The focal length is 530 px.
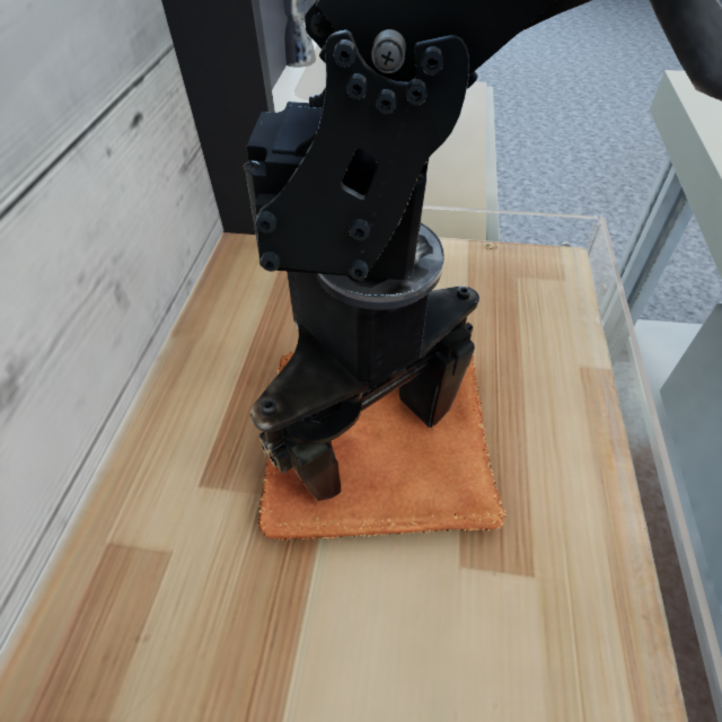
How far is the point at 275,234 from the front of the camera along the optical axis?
133mm

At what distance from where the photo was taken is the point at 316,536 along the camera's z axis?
0.222 m

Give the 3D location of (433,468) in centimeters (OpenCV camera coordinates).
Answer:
(3.2, 4.8, 23.5)

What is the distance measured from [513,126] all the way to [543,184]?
30.8 centimetres

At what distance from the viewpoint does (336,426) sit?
18.3 centimetres

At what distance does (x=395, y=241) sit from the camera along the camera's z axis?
0.138 meters

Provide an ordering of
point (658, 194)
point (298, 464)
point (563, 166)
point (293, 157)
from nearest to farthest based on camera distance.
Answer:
point (293, 157) < point (298, 464) < point (658, 194) < point (563, 166)

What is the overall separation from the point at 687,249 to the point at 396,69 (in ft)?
4.272

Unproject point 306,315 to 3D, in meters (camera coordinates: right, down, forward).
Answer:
(-0.020, -0.017, 0.194)

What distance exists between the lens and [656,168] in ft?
4.561

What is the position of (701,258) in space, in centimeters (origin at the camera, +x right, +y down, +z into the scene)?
(73.5, -22.1, 115.3)

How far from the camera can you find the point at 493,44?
9.8 centimetres

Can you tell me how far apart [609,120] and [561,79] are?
29.7 centimetres

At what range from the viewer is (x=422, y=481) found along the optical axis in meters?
0.229

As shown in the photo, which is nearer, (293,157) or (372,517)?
(293,157)

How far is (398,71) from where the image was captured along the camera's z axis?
104 mm

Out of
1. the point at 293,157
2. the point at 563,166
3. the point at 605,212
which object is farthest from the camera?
the point at 563,166

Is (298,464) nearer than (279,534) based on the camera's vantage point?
Yes

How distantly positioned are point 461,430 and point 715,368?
0.454 metres

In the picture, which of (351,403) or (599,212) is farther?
(599,212)

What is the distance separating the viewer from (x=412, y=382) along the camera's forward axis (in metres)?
0.239

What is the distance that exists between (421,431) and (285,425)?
9.2cm

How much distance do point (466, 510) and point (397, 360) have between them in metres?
0.078
